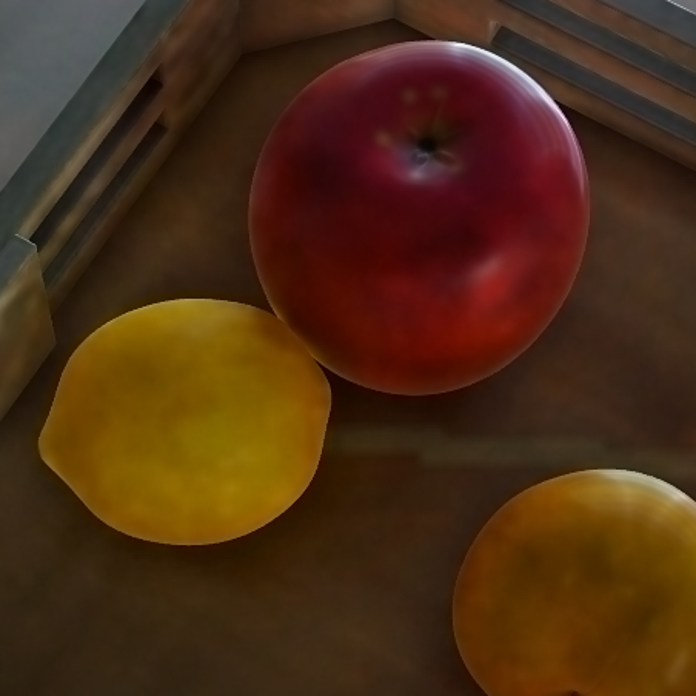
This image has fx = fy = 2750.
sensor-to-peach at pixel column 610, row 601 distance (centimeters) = 56.2
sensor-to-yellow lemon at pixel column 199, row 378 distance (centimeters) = 58.5
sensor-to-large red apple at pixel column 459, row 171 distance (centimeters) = 58.8
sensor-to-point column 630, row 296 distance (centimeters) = 65.3
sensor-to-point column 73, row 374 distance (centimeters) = 59.5
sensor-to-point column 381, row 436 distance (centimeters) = 63.6
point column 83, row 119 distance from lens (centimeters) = 61.7
